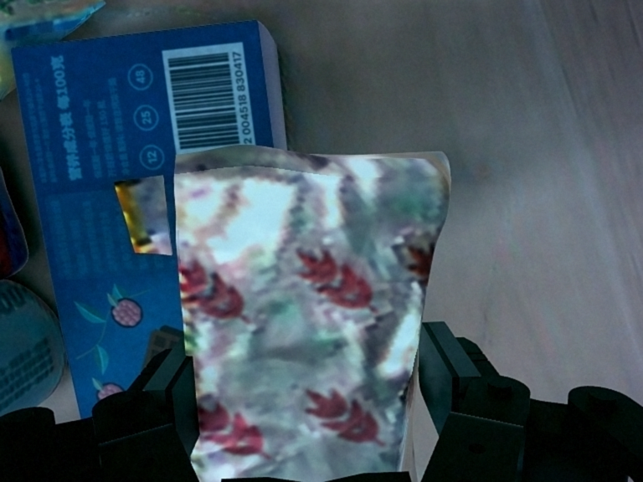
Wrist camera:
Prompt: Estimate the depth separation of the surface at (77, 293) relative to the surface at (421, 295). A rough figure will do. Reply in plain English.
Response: Along the optical axis, the surface at (77, 293) is offset behind the surface at (421, 295) by 8 cm.

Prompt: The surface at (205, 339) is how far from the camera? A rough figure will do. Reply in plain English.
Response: The surface at (205, 339) lies at roughly 13 cm from the camera.

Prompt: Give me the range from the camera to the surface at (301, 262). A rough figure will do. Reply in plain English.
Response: Looking through the camera, the surface at (301, 262) is about 13 cm away.

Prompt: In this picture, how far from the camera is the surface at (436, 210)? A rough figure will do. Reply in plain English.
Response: Along the camera's viewing axis, the surface at (436, 210) is 13 cm out.

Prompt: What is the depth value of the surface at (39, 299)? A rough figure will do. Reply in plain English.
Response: The surface at (39, 299) lies at roughly 26 cm from the camera.

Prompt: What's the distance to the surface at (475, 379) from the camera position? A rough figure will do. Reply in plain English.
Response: Relative to the camera, the surface at (475, 379) sits at a depth of 11 cm.

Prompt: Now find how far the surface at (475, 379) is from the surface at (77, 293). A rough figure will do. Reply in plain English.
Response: The distance separating the surface at (77, 293) and the surface at (475, 379) is roughly 17 cm.

